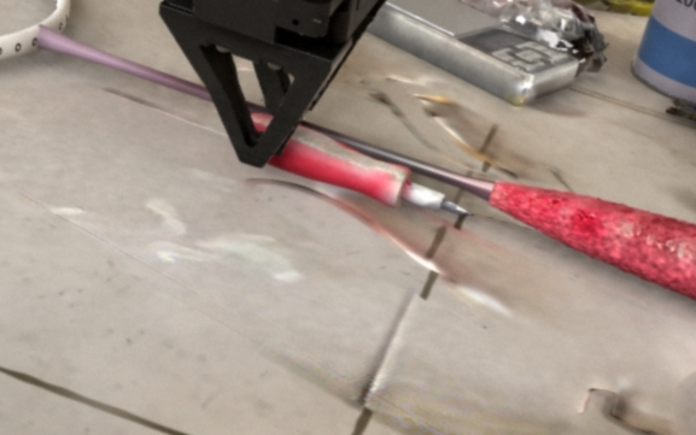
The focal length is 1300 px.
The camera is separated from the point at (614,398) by 45.1 cm.
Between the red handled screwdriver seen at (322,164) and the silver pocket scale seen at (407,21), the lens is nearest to the red handled screwdriver.
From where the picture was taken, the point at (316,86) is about 47.2 cm away.
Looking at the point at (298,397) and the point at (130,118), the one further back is the point at (130,118).
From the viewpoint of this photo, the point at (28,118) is 53.5 cm away.
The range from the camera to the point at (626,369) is 47.0 cm.
